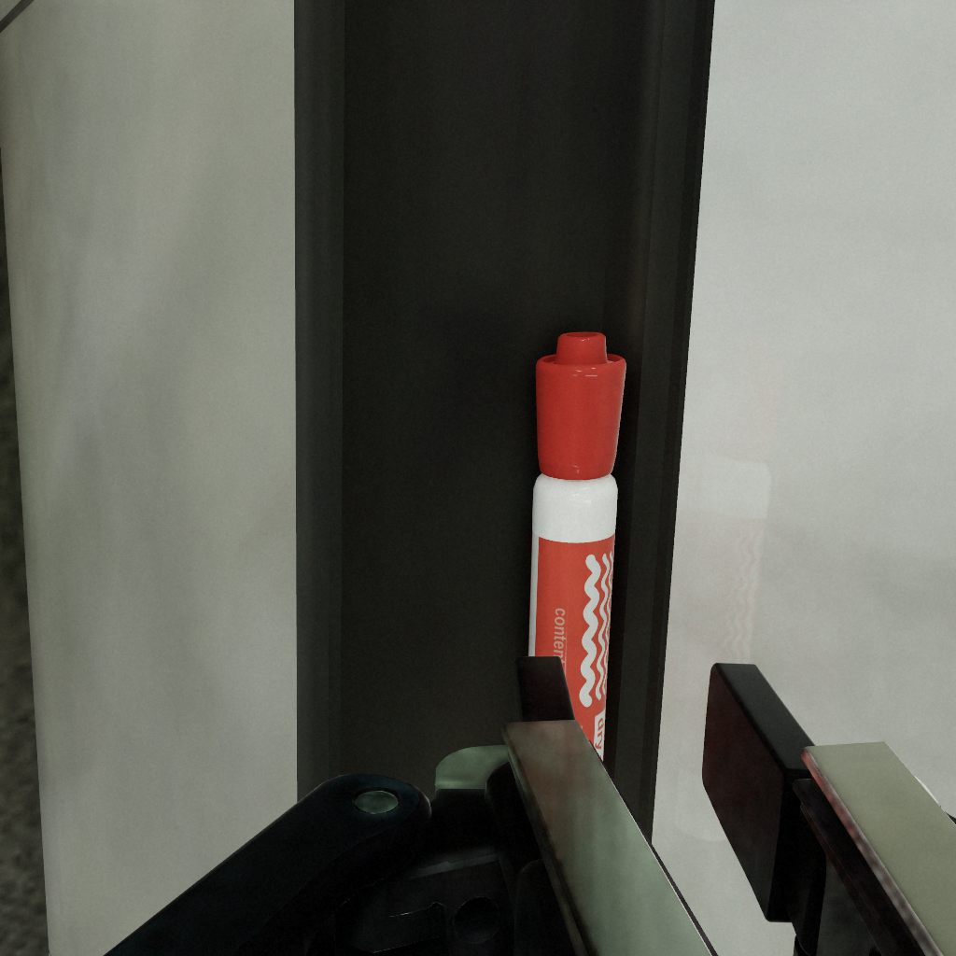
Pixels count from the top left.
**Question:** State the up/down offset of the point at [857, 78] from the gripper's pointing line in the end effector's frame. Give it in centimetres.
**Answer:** Looks like 10.2 centimeters up.

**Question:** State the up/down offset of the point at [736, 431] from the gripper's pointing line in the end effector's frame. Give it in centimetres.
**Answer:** Looks like 3.7 centimeters up.

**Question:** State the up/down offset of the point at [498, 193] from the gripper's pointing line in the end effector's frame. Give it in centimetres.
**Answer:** Looks like 8.4 centimeters up.

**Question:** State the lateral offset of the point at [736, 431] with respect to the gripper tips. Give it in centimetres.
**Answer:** Roughly 2.8 centimeters to the right.

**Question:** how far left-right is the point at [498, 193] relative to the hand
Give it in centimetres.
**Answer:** 1.9 centimeters to the left, more or less.

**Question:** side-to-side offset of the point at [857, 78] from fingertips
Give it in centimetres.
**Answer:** Roughly 4.0 centimeters to the right for the point at [857, 78].

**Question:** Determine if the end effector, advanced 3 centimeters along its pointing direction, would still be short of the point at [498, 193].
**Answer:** Yep.

